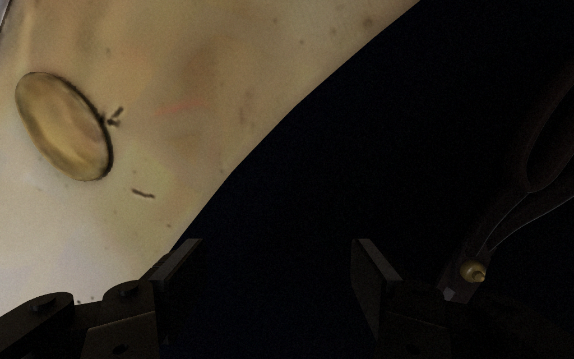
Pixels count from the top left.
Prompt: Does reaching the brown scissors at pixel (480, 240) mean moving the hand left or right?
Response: Right.

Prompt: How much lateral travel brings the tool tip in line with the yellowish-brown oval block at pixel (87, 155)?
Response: 13 cm left.

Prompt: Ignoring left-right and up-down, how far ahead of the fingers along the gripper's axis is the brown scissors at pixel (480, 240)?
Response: 6 cm.

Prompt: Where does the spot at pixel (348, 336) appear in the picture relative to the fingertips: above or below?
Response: Below.

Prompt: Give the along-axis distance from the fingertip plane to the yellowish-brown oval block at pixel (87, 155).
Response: 7 cm.

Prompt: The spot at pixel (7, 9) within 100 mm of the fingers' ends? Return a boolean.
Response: False

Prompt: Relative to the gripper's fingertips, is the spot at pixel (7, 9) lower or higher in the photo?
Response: Higher.

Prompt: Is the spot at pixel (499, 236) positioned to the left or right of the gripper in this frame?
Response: Right.

